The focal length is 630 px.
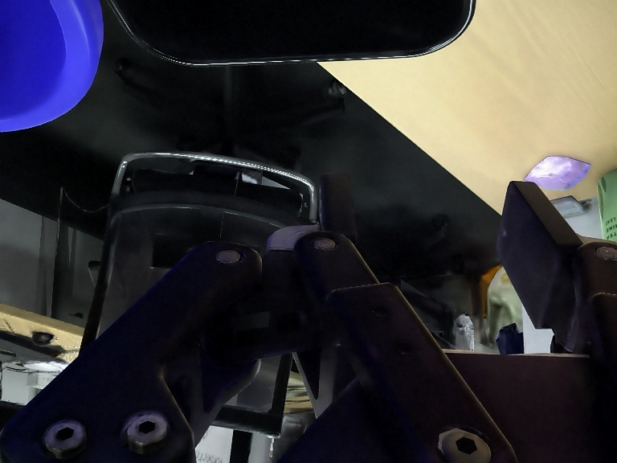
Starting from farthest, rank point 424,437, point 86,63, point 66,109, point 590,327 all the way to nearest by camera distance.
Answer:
point 66,109
point 86,63
point 590,327
point 424,437

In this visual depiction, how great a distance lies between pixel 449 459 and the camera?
71 mm

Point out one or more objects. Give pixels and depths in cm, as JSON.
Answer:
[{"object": "purple wrapper", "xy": [543, 174], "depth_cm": 84.3}]

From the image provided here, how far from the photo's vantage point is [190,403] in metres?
0.104

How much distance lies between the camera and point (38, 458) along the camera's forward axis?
75 mm

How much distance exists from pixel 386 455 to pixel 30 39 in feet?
0.543

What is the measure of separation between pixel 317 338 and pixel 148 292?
3.7cm

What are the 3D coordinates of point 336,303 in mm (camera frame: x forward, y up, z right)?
(99, -11, 4)

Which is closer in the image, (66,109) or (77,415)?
(77,415)

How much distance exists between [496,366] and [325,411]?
0.089 ft

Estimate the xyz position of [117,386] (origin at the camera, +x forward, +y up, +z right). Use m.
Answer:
(0.086, -0.021, -0.026)

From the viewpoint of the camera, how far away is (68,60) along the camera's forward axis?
0.152 meters

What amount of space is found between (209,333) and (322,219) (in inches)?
1.49

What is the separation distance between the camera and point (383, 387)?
0.082m

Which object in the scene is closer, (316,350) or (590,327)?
(590,327)

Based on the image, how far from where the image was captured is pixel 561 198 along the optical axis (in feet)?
2.961

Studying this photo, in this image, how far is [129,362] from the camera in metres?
0.090

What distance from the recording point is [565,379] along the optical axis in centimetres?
9.4
